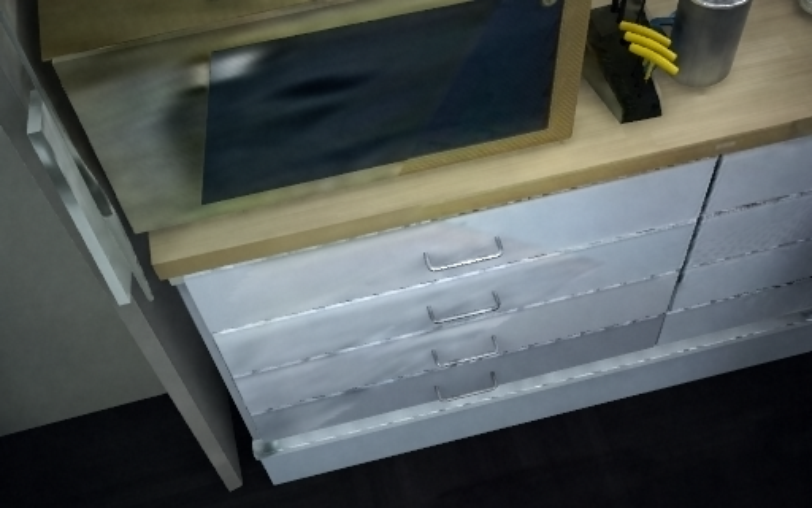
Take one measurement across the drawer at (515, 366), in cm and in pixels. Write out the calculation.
Physical span ≈ 76.4 cm
Endpoints: (257, 429), (658, 332)
Apparent span = √((658 − 257)² + (429 − 332)²) = 413 px
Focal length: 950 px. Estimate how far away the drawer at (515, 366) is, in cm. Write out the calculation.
Depth = focal length × physical span / apparent span = 950 × 76.4 / 413 = 175.7 cm
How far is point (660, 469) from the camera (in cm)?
194.0
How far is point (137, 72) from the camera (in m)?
1.046
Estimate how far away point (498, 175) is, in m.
1.297
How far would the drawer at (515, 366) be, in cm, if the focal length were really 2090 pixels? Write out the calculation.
Depth = focal length × physical span / apparent span = 2090 × 76.4 / 413 = 386.6 cm
